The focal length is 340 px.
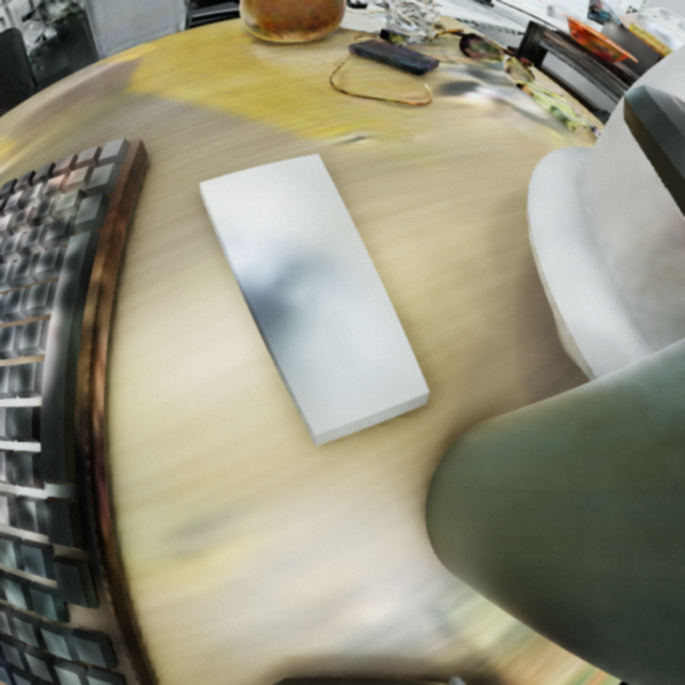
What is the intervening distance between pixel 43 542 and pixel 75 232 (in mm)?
144

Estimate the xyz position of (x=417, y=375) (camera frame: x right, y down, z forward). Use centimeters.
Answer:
(2.8, 1.2, 12.3)

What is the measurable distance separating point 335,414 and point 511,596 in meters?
0.08

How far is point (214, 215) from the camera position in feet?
0.47

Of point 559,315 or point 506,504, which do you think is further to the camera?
point 559,315

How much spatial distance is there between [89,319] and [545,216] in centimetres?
18.7

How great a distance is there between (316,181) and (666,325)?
0.16 m

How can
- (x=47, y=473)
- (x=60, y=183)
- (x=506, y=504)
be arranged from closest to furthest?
(x=506, y=504)
(x=47, y=473)
(x=60, y=183)

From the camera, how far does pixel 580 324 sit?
9.1 centimetres

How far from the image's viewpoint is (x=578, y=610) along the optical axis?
1.24 inches

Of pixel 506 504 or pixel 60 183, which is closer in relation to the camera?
pixel 506 504

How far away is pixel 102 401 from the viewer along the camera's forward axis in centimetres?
11.1

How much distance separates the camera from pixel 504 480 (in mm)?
67

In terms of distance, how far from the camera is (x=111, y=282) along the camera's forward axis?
12.9 cm

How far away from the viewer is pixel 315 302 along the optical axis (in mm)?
131

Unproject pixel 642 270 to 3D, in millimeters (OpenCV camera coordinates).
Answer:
(94, -23, 73)

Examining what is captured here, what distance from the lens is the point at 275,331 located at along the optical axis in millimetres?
125
